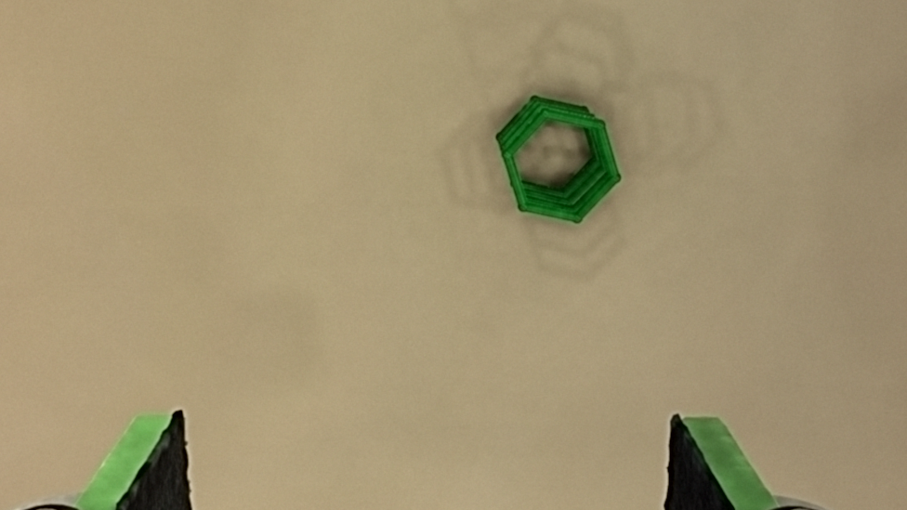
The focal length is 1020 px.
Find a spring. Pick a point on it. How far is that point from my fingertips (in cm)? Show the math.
Where the fingertips would meet: pixel (430, 433), depth ~ 19.5 cm
Spring: pixel (514, 137), depth ~ 32.2 cm
Ahead = object depth - fingertip depth = 32.2 - 19.5 = 12.7 cm
Right of the fingertips ~ 2.4 cm
Down from the fingertips ~ -6.2 cm
Total distance = sqrt(ahead**2 + right**2 + down**2) = sqrt(12.7**2 + 2.4**2 + (-6.2)**2) = 14.3 cm
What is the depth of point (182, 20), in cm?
34.1
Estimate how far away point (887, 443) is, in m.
0.369
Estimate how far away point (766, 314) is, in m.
0.360
